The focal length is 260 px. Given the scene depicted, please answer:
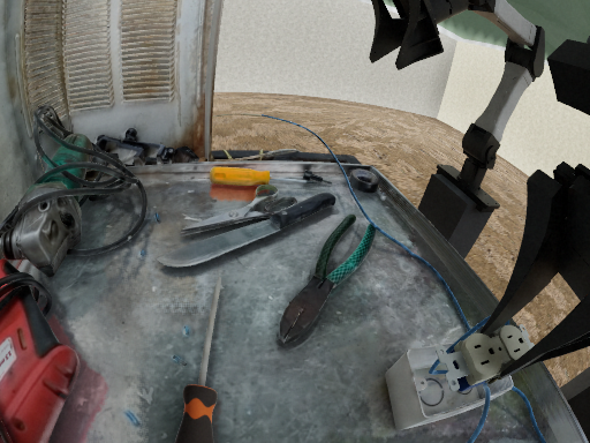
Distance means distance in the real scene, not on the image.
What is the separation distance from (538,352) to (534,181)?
0.314 feet

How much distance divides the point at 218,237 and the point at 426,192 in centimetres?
55.7

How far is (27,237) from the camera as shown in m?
0.17

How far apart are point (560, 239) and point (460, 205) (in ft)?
1.57

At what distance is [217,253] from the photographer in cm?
28.4

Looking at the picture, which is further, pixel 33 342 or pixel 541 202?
pixel 33 342

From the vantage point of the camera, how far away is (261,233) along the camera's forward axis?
32.1 cm

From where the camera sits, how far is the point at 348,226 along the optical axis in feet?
1.17

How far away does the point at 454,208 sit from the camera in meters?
0.55

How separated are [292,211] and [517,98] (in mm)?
590

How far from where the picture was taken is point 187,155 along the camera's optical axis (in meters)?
0.41

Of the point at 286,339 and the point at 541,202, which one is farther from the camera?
the point at 286,339

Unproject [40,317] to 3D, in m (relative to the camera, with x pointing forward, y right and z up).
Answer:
(0.138, -0.214, -0.081)

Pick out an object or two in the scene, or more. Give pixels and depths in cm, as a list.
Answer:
- metal scissors (211,224): 32.1 cm
- green angle grinder (54,235): 19.9 cm
- black handled knife (188,256): 27.3 cm
- yellow screwdriver (233,174): 40.5 cm
- green handled pliers (307,313): 23.0 cm

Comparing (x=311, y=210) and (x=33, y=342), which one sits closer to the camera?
(x=33, y=342)

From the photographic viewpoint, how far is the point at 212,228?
323 millimetres

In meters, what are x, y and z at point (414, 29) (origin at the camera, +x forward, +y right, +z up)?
(0.268, 0.162, 0.261)

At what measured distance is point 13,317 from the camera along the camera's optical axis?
0.399 ft
